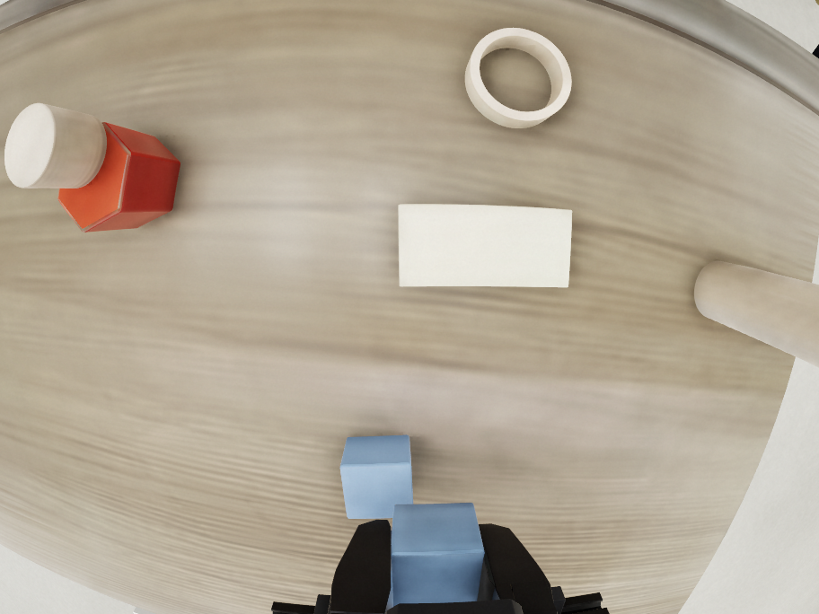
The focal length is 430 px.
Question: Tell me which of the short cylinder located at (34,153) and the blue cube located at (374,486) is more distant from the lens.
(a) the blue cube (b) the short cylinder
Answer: a

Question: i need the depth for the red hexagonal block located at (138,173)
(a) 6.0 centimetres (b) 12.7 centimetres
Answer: b

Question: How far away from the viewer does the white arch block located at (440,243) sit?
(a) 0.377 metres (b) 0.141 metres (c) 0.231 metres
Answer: b

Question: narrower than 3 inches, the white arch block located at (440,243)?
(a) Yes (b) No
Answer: a

